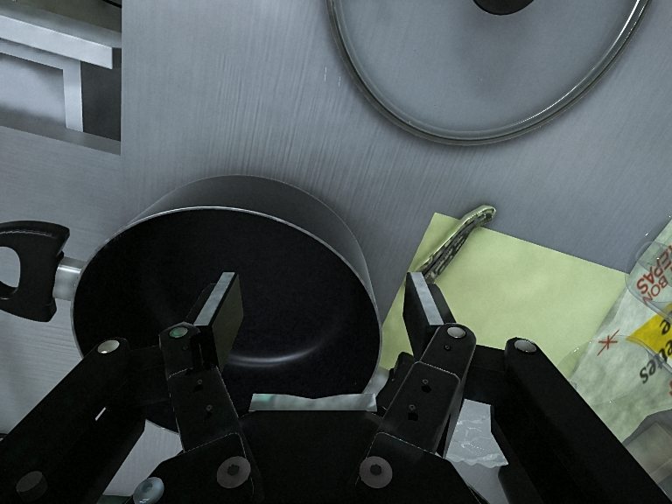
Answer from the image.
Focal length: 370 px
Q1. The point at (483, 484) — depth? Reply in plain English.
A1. About 56.2 cm from the camera.

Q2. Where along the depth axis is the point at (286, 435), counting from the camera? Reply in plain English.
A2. Close to 7.5 cm.

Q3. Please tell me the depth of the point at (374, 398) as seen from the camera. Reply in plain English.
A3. Maybe 9.0 cm.

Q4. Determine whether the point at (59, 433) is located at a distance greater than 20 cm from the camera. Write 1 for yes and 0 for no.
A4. 0

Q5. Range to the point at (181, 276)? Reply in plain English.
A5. It's 37.4 cm away.

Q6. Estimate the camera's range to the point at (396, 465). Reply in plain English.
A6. 6.6 cm from the camera.

